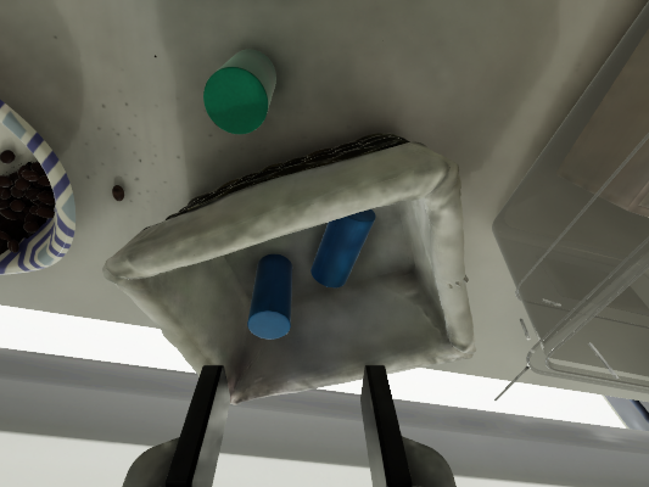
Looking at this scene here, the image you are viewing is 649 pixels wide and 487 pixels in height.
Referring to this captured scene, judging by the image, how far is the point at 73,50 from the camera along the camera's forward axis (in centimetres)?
18.5

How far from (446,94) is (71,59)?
0.725ft

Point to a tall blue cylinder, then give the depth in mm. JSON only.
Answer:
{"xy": [336, 255], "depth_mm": 234}

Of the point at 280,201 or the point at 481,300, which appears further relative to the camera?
the point at 481,300

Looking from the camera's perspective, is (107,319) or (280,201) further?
(107,319)

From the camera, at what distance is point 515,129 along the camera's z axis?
0.228 m

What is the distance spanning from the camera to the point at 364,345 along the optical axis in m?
0.246

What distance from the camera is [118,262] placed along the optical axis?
0.163 meters

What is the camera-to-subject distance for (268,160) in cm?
23.0

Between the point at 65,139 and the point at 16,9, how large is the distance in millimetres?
70

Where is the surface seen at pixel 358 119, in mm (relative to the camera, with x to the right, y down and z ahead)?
(21, -79, 218)

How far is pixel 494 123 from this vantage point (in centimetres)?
22.5

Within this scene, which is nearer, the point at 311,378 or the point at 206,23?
the point at 206,23

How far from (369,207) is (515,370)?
0.344 meters

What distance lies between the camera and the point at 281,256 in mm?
265

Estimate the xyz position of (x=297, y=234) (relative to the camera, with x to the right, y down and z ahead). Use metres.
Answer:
(-0.021, -0.007, 0.256)

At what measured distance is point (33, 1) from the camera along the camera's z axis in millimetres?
171

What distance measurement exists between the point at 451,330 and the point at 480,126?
0.432 ft

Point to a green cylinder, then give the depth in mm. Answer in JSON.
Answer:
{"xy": [233, 91], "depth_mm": 147}
